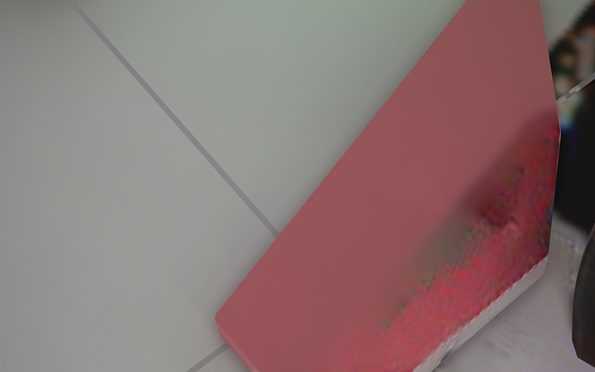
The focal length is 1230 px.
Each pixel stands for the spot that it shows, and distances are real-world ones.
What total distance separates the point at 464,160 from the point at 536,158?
0.040 meters

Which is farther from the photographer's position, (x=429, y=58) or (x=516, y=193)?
(x=429, y=58)

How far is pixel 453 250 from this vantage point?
664mm

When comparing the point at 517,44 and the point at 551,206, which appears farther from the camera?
the point at 517,44

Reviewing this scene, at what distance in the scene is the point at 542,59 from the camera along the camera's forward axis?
0.721 meters

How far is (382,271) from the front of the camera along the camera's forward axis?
0.661m

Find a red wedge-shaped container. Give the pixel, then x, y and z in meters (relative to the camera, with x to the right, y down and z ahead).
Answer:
(391, 236), at (0.051, 0.028, 0.671)

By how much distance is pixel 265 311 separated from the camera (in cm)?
65.5

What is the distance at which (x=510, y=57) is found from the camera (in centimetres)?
72.3

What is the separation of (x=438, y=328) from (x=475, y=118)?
0.132m

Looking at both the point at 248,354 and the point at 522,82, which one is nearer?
the point at 248,354

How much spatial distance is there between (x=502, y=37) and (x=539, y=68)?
0.100 feet

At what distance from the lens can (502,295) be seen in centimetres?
65.0

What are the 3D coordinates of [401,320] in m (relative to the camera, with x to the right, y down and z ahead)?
(0.055, 0.070, 0.646)

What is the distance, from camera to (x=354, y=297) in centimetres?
65.5

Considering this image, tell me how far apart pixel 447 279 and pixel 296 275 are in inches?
3.19

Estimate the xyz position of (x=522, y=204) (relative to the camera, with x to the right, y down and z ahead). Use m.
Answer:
(0.123, 0.010, 0.674)

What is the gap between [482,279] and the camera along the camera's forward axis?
654mm
